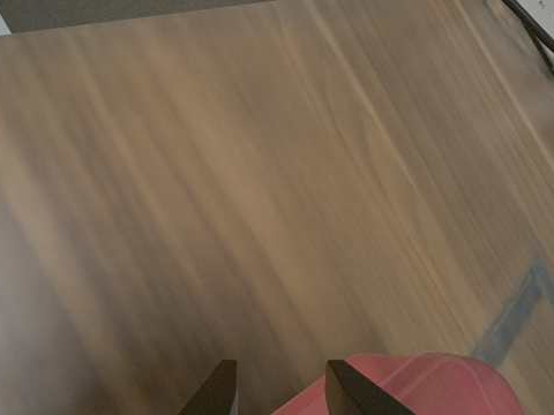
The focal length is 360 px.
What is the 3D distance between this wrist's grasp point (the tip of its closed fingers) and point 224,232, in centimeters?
6.1

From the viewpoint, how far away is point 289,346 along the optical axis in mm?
137

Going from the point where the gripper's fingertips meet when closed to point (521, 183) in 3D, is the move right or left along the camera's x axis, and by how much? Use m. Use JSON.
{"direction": "right", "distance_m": 0.171}

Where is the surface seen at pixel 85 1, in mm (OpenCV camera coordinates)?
(-606, -653, 1072)

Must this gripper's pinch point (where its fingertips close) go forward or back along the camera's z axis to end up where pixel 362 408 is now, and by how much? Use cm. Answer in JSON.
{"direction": "back", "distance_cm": 2.3}

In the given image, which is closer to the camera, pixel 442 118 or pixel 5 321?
pixel 5 321

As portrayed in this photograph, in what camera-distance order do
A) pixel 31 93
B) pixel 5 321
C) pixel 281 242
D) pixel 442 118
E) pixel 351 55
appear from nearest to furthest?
pixel 5 321 < pixel 31 93 < pixel 281 242 < pixel 351 55 < pixel 442 118

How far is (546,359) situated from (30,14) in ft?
4.33

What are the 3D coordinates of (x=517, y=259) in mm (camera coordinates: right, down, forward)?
(150, 33, 239)

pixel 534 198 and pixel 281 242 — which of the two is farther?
pixel 534 198

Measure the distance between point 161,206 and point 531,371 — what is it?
22.2 cm

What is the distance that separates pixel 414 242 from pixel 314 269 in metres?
0.07

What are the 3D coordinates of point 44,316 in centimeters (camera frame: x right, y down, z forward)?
(-6.8, 3.2, 9.8)

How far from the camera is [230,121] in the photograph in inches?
6.02

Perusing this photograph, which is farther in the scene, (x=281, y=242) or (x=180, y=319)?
(x=281, y=242)

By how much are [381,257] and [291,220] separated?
0.05 metres

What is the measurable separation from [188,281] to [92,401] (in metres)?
0.04

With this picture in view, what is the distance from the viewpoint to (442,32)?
0.28m

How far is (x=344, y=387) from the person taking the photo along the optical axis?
75 millimetres

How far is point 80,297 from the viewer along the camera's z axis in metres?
0.10

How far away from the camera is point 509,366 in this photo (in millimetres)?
204

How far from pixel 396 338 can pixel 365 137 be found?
4.00 inches

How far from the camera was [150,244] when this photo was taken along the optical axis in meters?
0.12

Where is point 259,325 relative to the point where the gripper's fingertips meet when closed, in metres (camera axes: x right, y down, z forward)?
(-0.008, 0.001, 0.043)

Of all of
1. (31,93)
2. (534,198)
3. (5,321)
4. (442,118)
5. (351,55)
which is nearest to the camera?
(5,321)

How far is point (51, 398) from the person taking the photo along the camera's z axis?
3.68 inches

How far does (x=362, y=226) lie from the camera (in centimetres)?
17.7
